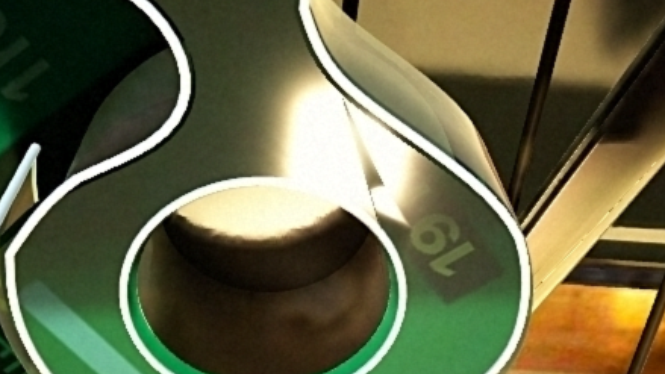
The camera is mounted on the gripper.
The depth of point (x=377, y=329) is 0.103 metres.
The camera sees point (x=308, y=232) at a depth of 0.118 metres.
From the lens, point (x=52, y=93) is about 0.108 metres away.
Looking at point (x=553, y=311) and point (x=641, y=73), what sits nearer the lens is point (x=641, y=73).
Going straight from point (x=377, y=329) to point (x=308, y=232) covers 0.021 metres.
